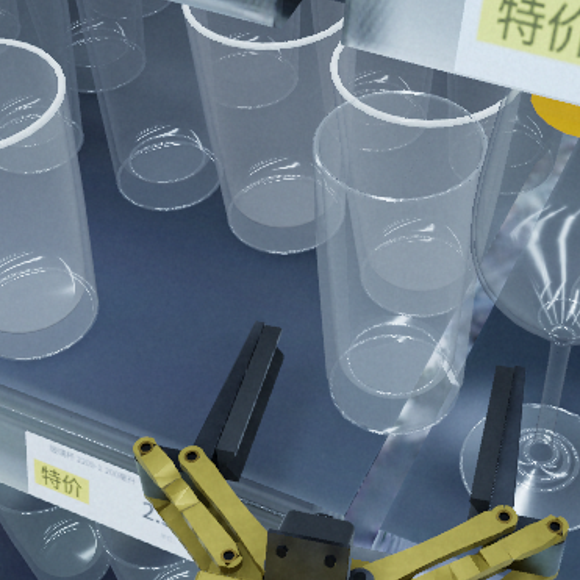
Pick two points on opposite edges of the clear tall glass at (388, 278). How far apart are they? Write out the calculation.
Real span ≈ 15.1 cm
Edge pixels: (375, 433), (405, 90)
Apparent span = sqrt((405 - 375)^2 + (433 - 90)^2) = 344 px
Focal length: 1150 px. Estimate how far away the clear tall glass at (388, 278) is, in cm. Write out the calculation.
Distance from the camera = focal length * real span / apparent span = 1150 * 15.1 / 344 = 50.5 cm
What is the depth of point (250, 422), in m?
0.472
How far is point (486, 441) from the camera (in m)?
0.449
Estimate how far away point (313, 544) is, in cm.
36.8
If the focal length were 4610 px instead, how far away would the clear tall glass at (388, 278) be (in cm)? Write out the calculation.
Distance from the camera = focal length * real span / apparent span = 4610 * 15.1 / 344 = 202.4 cm
